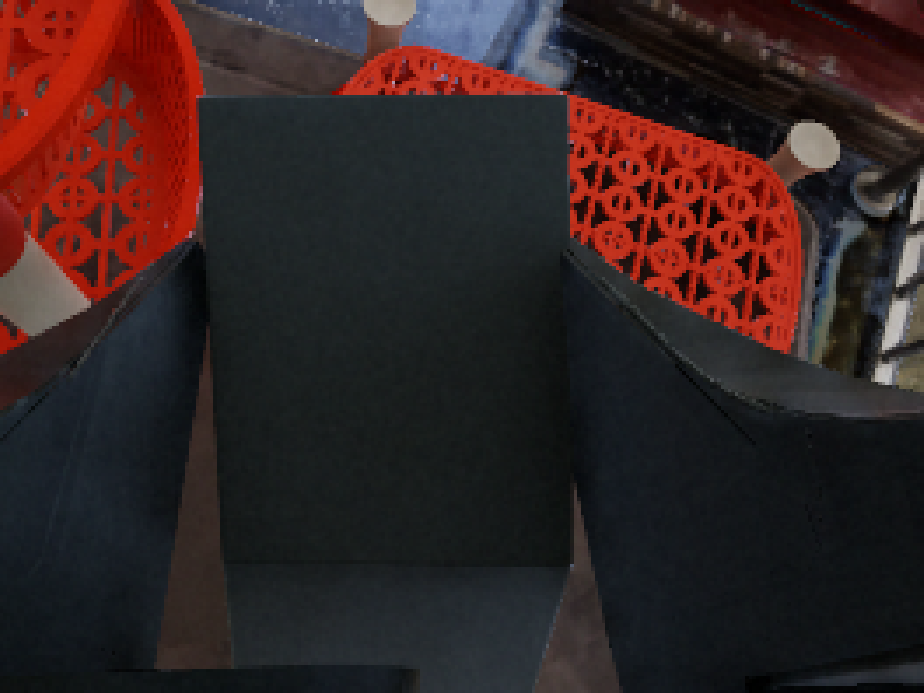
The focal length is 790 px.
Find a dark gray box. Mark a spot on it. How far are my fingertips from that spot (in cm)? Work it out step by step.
Where the fingertips would meet: at (368, 225), depth ≈ 14.5 cm
Dark gray box: at (460, 484), depth ≈ 13.2 cm
Ahead = object depth - fingertip depth = 13.2 - 14.5 = -1.3 cm
Right of the fingertips ≈ 1.6 cm
Down from the fingertips ≈ 4.4 cm
Straight-line distance = √(ahead² + right² + down²) = √((-1.3)² + 1.6² + 4.4²) = 4.9 cm
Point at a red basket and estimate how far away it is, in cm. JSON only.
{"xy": [768, 183], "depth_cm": 47.7}
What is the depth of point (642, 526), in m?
0.102
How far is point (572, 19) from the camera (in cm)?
136.7
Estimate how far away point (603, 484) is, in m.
0.118
